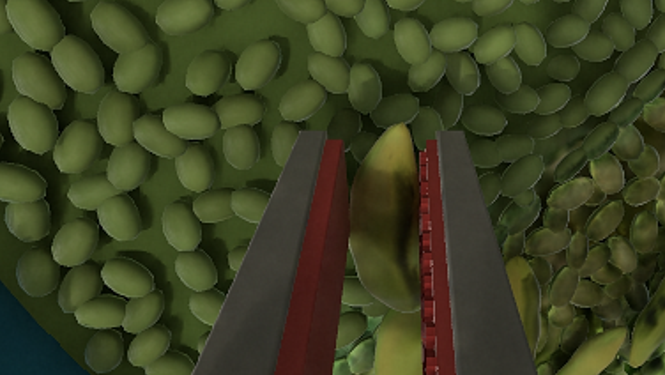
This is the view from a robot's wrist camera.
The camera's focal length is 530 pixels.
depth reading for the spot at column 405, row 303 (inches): 4.5
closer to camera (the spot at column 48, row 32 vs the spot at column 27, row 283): spot at column 48, row 32
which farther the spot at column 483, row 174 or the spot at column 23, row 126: spot at column 483, row 174
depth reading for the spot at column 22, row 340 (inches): 5.1
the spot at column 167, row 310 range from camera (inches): 5.4
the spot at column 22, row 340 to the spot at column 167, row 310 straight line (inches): 1.2
